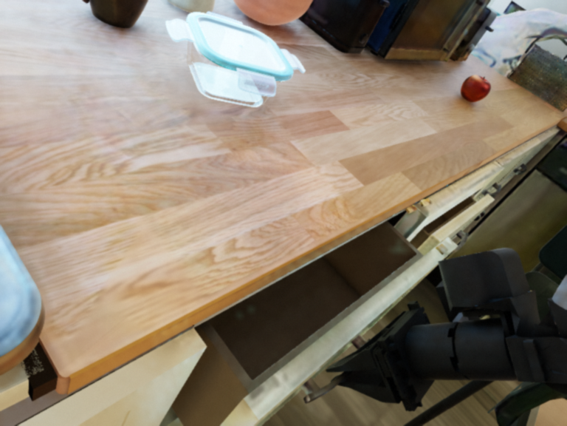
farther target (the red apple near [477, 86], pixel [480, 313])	red apple near [477, 86]
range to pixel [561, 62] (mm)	1508
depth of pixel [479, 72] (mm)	1429
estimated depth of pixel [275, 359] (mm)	515
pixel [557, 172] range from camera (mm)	1536
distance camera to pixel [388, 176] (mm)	571
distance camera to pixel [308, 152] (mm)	522
